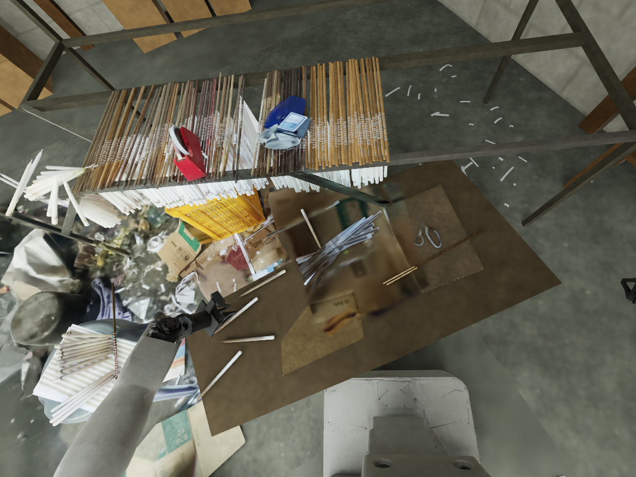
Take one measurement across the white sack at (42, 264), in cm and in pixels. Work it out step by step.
True size ≈ 30.2 cm
Endpoints: (39, 289), (47, 234)
Size in pixels = √((47 − 39)² + (289 − 234)²) = 56 px
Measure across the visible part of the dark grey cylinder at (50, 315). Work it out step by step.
True size ≈ 26.1 cm
Endpoints: (50, 291), (50, 345)
Size in pixels = 345 − 291 = 54 px
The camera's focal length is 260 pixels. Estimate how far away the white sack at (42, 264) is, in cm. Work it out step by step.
Distance = focal length × true size ÷ size in pixels = 260 × 30.2 ÷ 56 = 140.2 cm
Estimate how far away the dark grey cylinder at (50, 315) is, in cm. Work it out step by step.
Distance = focal length × true size ÷ size in pixels = 260 × 26.1 ÷ 54 = 125.7 cm
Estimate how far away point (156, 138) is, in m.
0.901
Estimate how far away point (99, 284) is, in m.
1.404
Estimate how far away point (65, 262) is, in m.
1.505
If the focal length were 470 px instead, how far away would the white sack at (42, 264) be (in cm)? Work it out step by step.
Distance = focal length × true size ÷ size in pixels = 470 × 30.2 ÷ 56 = 253.5 cm
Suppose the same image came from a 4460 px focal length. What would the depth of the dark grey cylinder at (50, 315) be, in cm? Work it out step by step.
Distance = focal length × true size ÷ size in pixels = 4460 × 26.1 ÷ 54 = 2155.7 cm
